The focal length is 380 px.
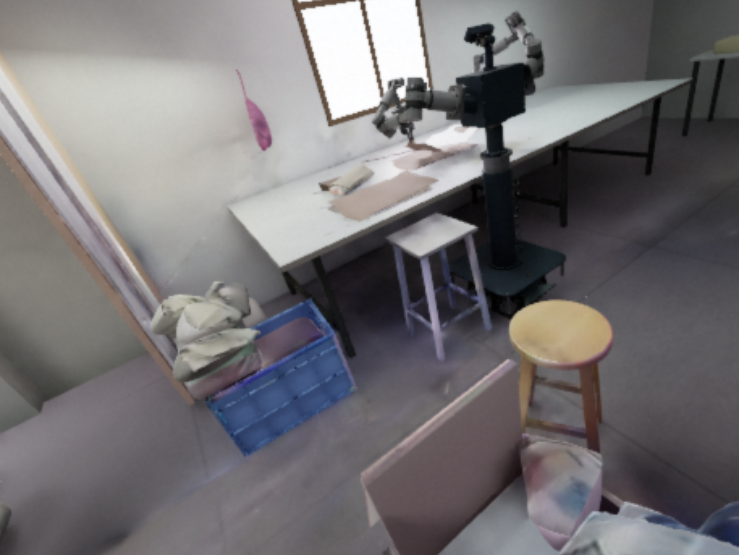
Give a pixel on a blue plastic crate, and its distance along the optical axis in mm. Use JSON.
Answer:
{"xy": [303, 392], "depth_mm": 1840}

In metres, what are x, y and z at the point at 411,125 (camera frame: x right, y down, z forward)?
(0.251, -0.908, 2.239)

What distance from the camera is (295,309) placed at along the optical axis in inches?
81.78

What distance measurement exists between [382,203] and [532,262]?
0.930 metres

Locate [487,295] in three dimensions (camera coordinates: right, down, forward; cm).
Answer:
(68.3, 10.3, 212.5)

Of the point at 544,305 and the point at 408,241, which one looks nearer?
the point at 544,305

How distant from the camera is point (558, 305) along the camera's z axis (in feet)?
4.070

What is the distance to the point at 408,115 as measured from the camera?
1.598m

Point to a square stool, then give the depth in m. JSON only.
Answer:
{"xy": [437, 232], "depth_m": 1.820}

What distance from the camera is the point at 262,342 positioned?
193.2cm

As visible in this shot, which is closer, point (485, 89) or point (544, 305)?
point (544, 305)

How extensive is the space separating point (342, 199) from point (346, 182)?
0.223 metres

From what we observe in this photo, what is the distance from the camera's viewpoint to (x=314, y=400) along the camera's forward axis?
74.36 inches

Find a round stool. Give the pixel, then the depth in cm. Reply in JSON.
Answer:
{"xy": [555, 329], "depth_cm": 115.0}

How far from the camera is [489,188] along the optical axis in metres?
1.895

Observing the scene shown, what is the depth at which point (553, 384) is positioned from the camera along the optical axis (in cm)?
143.4

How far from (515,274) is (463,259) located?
0.368 metres

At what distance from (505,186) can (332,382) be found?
1316 mm

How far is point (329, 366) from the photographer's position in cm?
185.4

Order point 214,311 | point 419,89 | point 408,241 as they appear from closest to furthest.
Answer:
point 419,89, point 214,311, point 408,241
